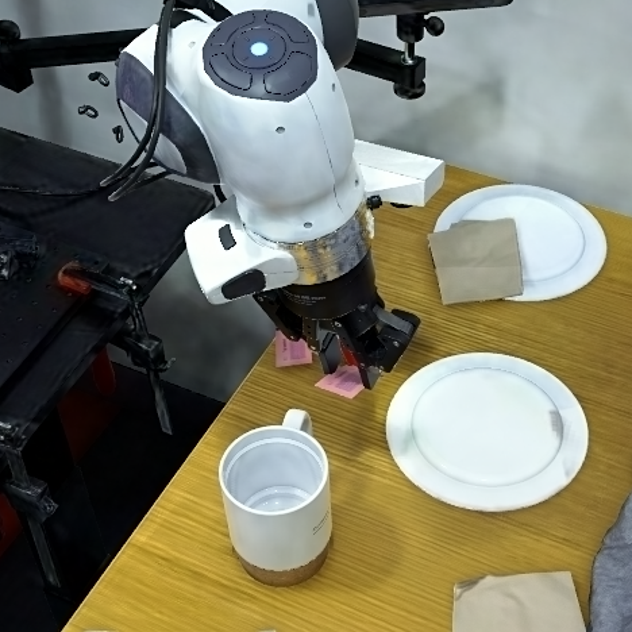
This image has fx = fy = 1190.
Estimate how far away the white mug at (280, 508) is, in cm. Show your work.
True size ~ 13.7 cm
Opposite edges: (265, 426), (295, 584)
Size in the image = sqrt((295 - 265)**2 + (584 - 426)**2) = 161 px
Distance from the camera = focal length * true size / size in the image = 1190 * 13.7 / 161 = 101.3 cm
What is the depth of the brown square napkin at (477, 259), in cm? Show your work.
True size ~ 9.5 cm
Opposite edges: (433, 266), (519, 254)
Size in the image = sqrt((519 - 433)**2 + (266 - 254)**2) = 87 px
Distance from the camera = focal length * true size / size in the image = 1190 * 9.5 / 87 = 129.9 cm
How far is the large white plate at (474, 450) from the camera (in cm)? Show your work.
True size ~ 19.0 cm
Opposite edges: (386, 432), (588, 432)
Size in the image = 588 - 386 = 202 px
Distance from the camera = focal length * true size / size in the image = 1190 * 19.0 / 202 = 111.9 cm
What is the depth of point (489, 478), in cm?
106.7
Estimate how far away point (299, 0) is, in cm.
79.0
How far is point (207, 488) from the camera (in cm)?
107.6
